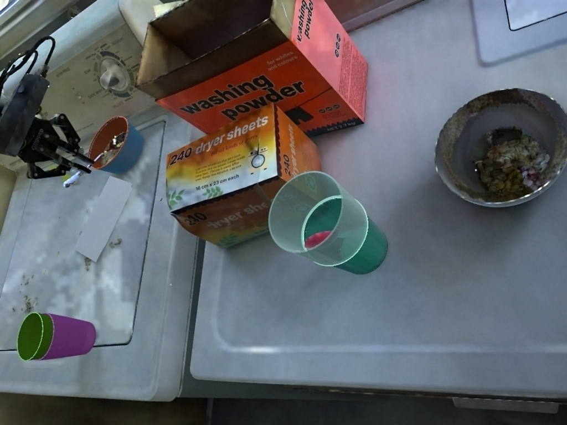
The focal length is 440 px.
### Depth to the bowl at pixel x=474, y=134, please.
1. 49 cm
2. 23 cm
1

### Would you say the dried flakes at pixel x=534, y=150 or the point at x=33, y=169 is farther from the camera?
1. the point at x=33, y=169
2. the dried flakes at pixel x=534, y=150
1

### In this picture, how far from the camera is the green cup at pixel x=364, y=250?
1. 47 cm
2. 102 cm
3. 218 cm
1

